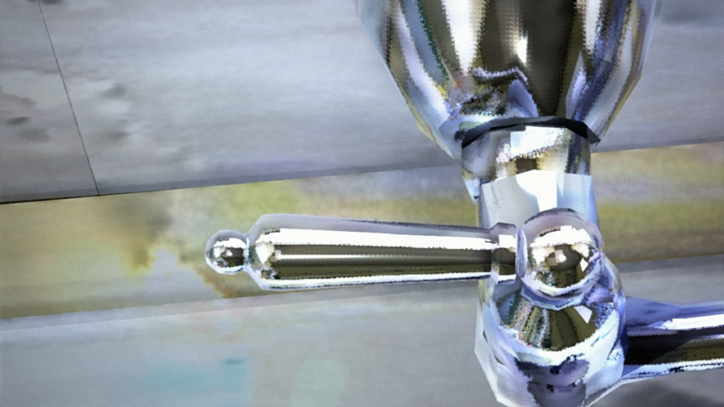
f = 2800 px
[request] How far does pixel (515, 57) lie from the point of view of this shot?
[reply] Around 0.639 metres
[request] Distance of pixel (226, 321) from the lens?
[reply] Around 0.796 metres
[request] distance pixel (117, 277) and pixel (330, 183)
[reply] Around 0.065 metres
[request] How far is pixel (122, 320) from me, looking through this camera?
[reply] Around 0.793 metres
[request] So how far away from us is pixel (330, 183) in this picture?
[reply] Around 0.786 metres
